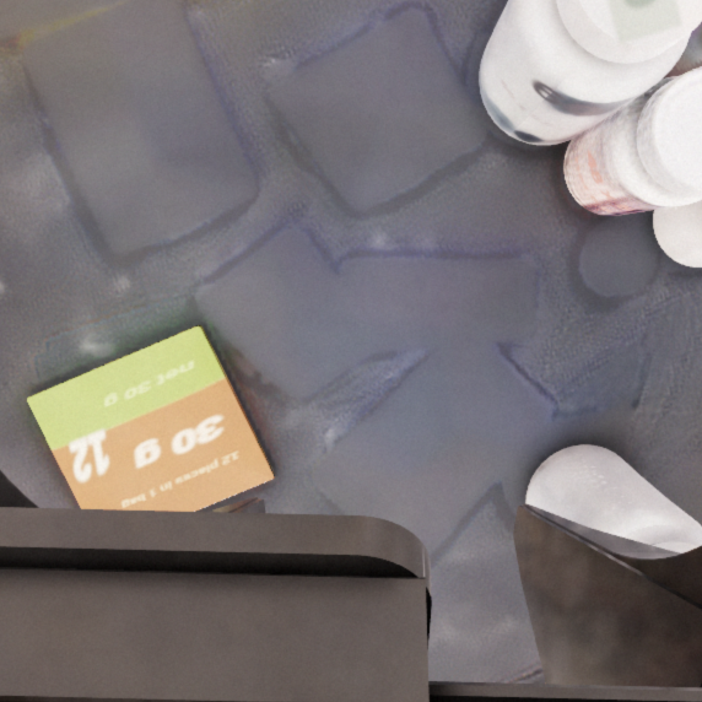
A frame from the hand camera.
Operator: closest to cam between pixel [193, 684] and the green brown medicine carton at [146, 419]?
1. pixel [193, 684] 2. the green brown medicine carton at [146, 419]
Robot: 1
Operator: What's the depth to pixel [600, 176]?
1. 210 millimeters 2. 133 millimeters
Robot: 1
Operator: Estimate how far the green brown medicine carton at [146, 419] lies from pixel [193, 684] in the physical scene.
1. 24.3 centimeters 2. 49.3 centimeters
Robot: 1
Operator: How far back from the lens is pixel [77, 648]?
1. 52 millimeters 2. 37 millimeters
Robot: 2
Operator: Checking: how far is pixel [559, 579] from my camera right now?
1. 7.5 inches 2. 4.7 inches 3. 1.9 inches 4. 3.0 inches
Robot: 2
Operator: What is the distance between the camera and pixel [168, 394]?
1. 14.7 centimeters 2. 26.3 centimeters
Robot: 2
